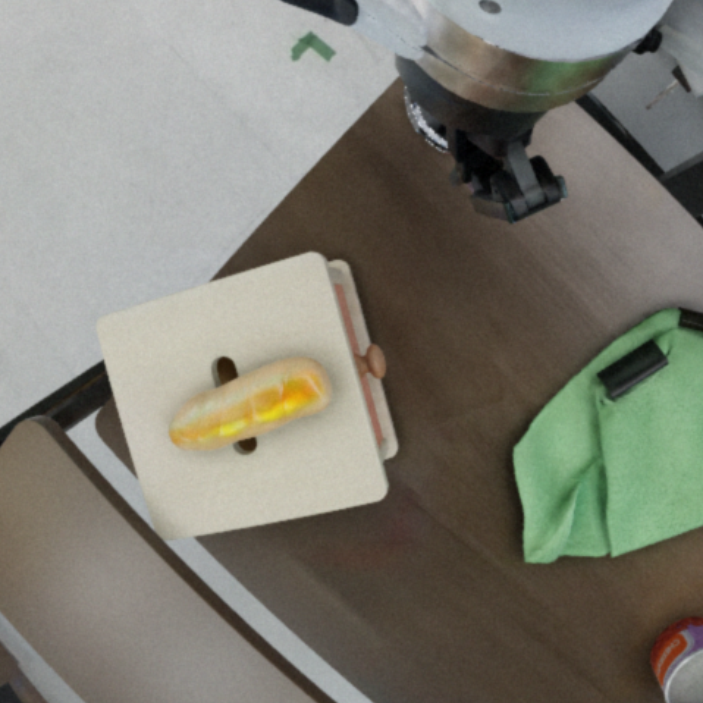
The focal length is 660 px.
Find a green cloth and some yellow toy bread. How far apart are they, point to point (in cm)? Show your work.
Green cloth: at (639, 457), depth ≈ 43.0 cm
Yellow toy bread: at (223, 405), depth ≈ 36.0 cm
Offset in the image plane ≈ 28.2 cm
Depth offset = 43.0 − 36.0 = 7.0 cm
Straight-line distance = √(offset in the image plane² + depth offset²) = √(28.2² + 7.0²) = 29.1 cm
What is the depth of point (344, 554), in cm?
48.6
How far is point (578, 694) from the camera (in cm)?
45.5
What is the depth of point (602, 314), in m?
0.447
